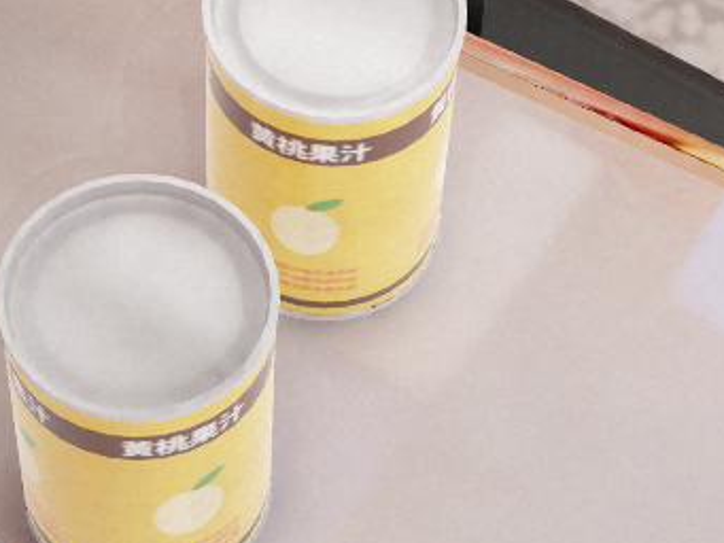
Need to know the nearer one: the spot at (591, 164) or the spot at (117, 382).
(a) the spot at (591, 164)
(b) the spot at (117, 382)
(b)
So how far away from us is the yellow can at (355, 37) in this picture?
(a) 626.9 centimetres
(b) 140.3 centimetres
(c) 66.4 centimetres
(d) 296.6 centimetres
(c)
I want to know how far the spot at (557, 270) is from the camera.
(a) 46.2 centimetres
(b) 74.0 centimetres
(b)
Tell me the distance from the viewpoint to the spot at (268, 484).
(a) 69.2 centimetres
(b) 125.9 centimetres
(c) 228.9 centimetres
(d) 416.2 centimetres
(a)
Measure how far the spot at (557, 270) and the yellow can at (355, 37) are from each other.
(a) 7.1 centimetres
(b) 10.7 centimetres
(b)
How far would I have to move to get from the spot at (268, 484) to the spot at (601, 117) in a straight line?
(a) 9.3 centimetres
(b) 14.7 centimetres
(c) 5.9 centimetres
(b)
